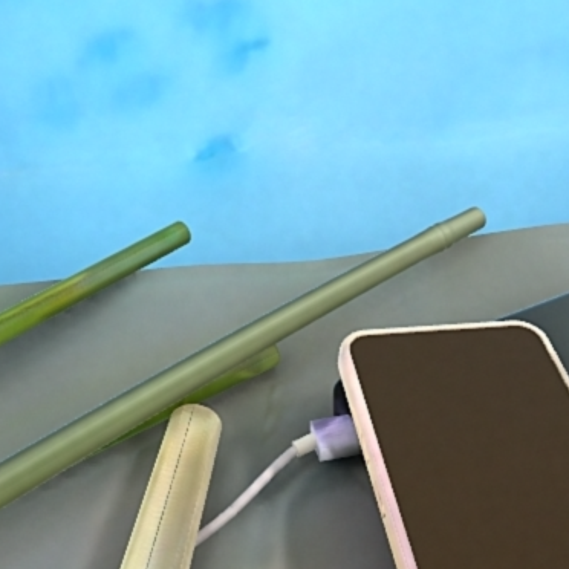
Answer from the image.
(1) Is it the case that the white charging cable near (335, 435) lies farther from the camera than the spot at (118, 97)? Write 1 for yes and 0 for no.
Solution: 0
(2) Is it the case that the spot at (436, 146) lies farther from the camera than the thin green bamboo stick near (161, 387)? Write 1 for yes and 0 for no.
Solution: 1
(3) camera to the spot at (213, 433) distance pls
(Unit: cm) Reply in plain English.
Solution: The spot at (213, 433) has a depth from the camera of 33.2 cm.
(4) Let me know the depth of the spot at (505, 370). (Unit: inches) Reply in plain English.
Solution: From the viewpoint of this photo, the spot at (505, 370) is 12.8 in away.
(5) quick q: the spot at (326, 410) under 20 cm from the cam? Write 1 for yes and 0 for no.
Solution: 0
